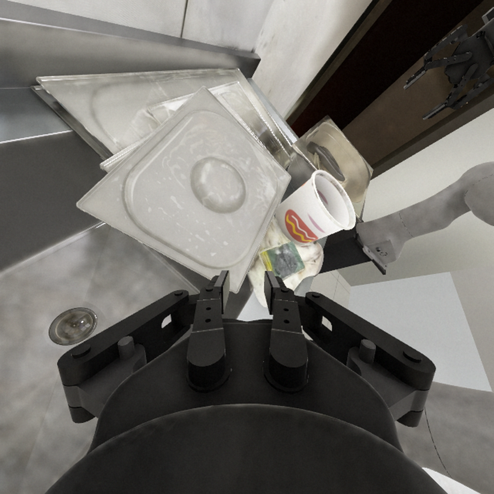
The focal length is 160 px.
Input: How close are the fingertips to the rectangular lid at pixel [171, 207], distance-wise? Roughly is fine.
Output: It's 19 centimeters.
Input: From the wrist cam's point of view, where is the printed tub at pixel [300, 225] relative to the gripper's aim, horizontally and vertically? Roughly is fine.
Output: 12 centimeters right and 3 centimeters up in the gripper frame.
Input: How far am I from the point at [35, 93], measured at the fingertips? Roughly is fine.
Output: I estimate 41 centimeters.
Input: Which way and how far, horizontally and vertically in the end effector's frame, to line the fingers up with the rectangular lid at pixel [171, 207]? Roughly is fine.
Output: In the end effector's frame, pointing the fingers straight at the rectangular lid at pixel [171, 207] calls for a shift of 12 centimeters left and 7 centimeters up.
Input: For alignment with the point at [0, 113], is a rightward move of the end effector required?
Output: no
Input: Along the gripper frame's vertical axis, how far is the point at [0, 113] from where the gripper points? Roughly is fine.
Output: In gripper coordinates, the vertical correction needed to align with the point at [0, 113] is 19 centimeters up.
